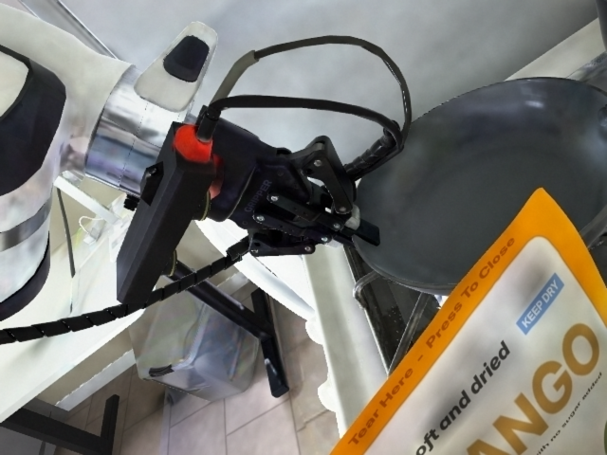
### am i right that pixel <106, 130> is further from camera than the stove grate at <402, 348>
Reply YES or NO.
NO.

### I want to know how far pixel <184, 416> is from the camera. Answer in centimetres. Round it. Digits only.
185

### How far apart, point to point, are the stove grate at <402, 348> and pixel <335, 269>? Answer in centimetres. Round it. Digits only.
17

### Pixel <568, 129> — depth? Answer in centimetres. Round it. Digits only.
34

### need distance pixel <568, 129> to pixel <184, 416>
Answer in centimetres. Round it. Digits only.
189

### Length of the straight line joining pixel <5, 27> and pixel <106, 130>? Answer in centimetres. Round it. Digits only.
8

### Say the depth of pixel <432, 292>. Answer in centimetres. Round it. Digits only.
30

### Judging by depth only, is pixel <335, 269> nearer to the viewer than pixel <5, 27>? Reply YES or NO.
NO.

